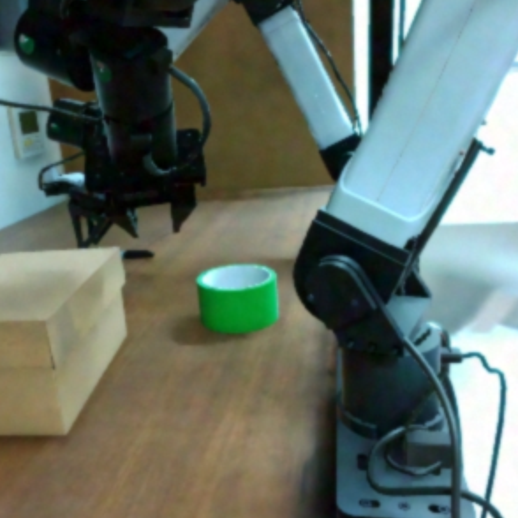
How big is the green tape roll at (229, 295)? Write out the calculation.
True size ≈ 8.4 cm
Edge pixels: (199, 298), (276, 298)
Size in the image = 276 - 199 = 77 px
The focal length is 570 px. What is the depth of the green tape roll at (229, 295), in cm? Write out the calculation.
Depth = focal length × true size / size in the image = 570 × 8.4 / 77 = 62.2 cm
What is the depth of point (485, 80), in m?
0.284
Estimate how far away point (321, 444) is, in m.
0.411
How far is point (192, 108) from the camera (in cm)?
141.0
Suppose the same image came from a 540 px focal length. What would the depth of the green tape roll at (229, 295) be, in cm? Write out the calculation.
Depth = focal length × true size / size in the image = 540 × 8.4 / 77 = 58.9 cm
